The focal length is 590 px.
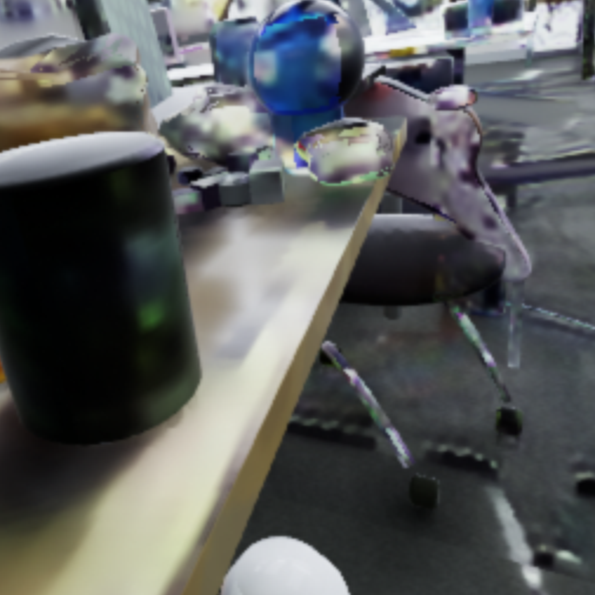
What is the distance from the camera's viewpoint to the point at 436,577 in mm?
1077

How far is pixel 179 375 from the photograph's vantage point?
0.209 meters

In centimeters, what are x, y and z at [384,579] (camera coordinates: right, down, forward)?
(13.3, 48.7, 107.1)

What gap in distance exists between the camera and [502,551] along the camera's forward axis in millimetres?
1127

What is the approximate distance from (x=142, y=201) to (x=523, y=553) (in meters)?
1.138

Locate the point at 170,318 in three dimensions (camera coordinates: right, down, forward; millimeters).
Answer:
(-46, 8, 199)

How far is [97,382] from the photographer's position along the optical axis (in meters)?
0.186

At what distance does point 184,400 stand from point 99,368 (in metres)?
0.040

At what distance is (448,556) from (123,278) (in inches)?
42.87

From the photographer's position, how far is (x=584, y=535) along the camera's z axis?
116.1 centimetres

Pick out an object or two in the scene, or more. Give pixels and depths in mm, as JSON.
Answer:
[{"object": "black cylinder", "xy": [62, 332], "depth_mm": 176}]

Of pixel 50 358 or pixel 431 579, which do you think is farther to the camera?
pixel 431 579

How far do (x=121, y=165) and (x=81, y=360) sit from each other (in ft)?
0.210

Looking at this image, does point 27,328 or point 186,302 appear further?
point 186,302

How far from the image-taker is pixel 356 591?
3.440 feet

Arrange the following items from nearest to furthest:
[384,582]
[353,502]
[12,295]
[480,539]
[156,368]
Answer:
[12,295] < [156,368] < [384,582] < [480,539] < [353,502]

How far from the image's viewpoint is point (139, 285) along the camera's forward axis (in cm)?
18.4

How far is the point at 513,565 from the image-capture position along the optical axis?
1.101m
